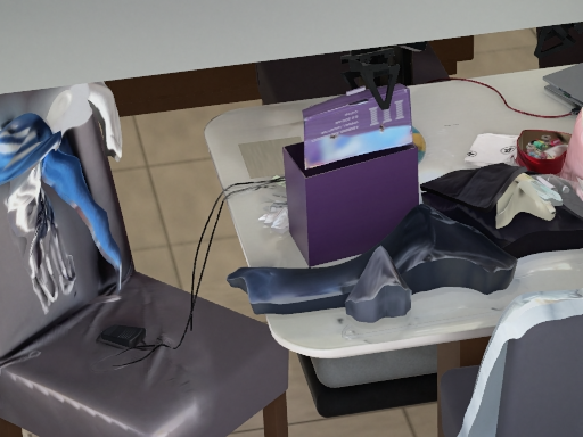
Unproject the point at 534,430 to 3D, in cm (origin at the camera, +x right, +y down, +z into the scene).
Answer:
(40.1, 35.0, 342.2)

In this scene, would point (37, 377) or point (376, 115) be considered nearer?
point (376, 115)

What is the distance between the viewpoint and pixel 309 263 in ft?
12.120

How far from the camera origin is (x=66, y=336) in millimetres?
4116

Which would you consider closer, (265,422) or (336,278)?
(336,278)

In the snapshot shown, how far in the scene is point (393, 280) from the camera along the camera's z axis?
3.523 meters

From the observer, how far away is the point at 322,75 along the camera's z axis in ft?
16.515

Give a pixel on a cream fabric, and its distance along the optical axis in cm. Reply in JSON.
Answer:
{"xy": [516, 192], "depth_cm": 369.2}

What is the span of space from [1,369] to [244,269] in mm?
628

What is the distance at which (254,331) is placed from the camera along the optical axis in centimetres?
409.4

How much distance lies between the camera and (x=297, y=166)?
3.640 metres

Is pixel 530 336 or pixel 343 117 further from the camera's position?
pixel 343 117

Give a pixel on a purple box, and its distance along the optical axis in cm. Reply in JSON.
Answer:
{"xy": [334, 219], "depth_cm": 366.9}

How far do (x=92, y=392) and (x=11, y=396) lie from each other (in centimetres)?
19.6

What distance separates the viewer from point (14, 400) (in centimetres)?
404.6

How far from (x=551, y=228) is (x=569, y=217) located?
0.051 m

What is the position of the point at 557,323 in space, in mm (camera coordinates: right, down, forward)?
(414, 164, 3232)

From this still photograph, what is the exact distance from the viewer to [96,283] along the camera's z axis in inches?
166.58

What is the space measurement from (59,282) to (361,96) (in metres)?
0.874
